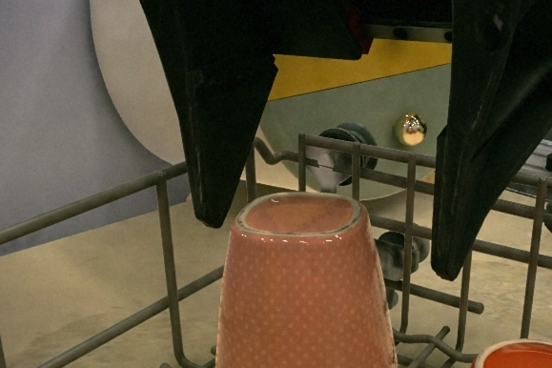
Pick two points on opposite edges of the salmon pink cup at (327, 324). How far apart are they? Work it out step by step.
Actual span ≈ 5.9 cm
Edges: (218, 324), (390, 324)
Span in pixels = 390 − 218 = 172 px
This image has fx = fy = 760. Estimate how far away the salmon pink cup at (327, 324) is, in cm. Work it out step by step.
Depth = focal length × actual span ÷ span in pixels = 760 × 5.9 ÷ 172 = 26.1 cm
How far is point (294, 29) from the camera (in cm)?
29.3
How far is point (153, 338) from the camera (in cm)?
37.9
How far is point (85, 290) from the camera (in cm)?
42.7
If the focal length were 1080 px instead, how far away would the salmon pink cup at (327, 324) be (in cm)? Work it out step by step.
Depth = focal length × actual span ÷ span in pixels = 1080 × 5.9 ÷ 172 = 37.0 cm
